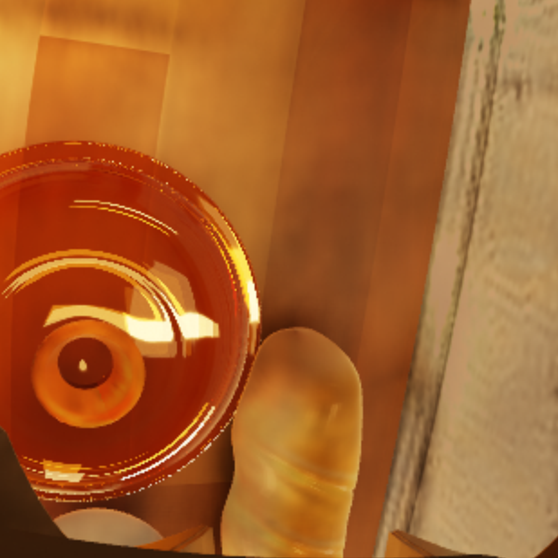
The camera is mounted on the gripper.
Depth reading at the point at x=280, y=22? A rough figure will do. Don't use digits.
Fourteen centimetres.
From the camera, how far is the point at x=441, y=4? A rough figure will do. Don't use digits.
Sixteen centimetres.
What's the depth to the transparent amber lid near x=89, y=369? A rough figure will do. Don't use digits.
Thirteen centimetres.
